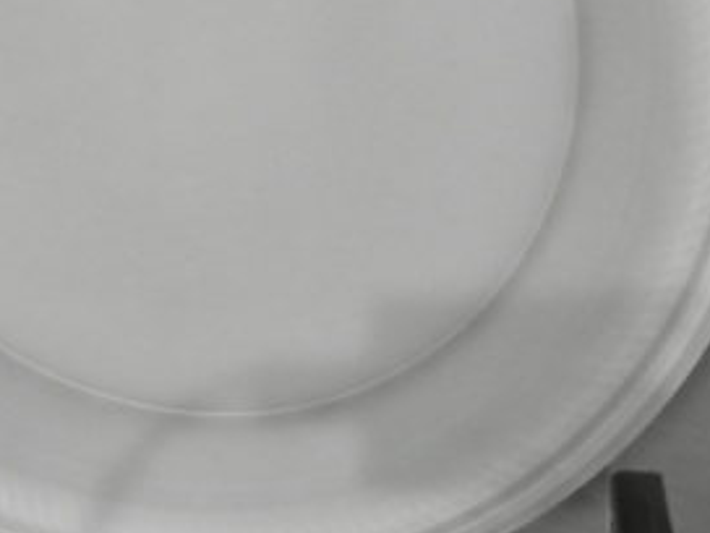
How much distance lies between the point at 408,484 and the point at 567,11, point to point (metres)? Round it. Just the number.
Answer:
0.10
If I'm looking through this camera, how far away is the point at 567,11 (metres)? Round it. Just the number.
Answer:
0.24
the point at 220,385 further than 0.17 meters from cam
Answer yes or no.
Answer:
Yes
